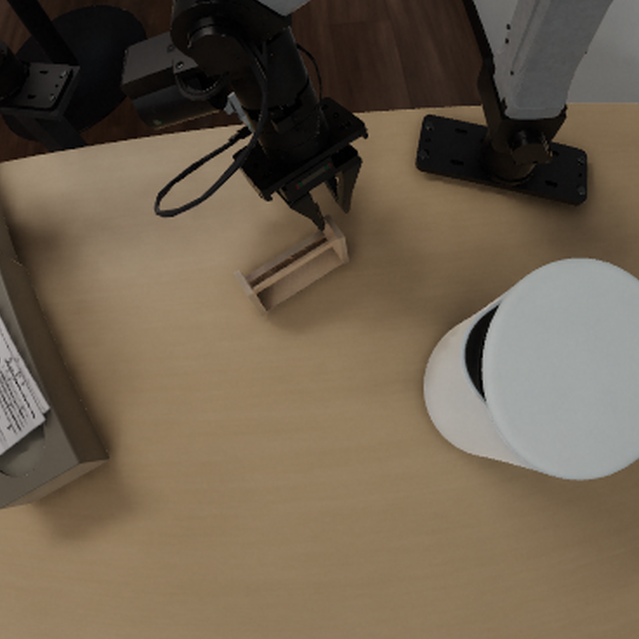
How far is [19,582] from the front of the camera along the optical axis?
19.12 inches

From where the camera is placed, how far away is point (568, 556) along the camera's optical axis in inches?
18.47

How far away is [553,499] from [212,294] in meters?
0.411

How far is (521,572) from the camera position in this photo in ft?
1.542

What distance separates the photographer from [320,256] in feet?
1.749

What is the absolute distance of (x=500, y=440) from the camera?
0.955 feet

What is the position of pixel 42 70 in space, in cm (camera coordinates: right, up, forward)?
(-38.2, 32.5, 58.4)

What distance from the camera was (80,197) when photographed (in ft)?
1.845

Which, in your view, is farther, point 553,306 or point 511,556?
point 511,556

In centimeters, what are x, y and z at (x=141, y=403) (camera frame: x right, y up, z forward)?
(-18.3, -9.0, 51.8)

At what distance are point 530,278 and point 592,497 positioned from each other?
0.325m

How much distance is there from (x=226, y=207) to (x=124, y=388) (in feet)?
0.730

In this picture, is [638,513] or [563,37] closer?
[563,37]

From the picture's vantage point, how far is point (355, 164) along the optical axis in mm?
418

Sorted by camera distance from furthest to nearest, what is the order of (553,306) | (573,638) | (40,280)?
(40,280) → (573,638) → (553,306)

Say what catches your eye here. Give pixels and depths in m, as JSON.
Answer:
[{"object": "card holder", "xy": [332, 250], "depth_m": 0.534}, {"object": "white paper card", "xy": [0, 405], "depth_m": 0.444}, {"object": "white electric kettle", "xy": [527, 389], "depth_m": 0.280}]

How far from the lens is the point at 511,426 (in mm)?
278

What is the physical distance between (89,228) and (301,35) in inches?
46.80
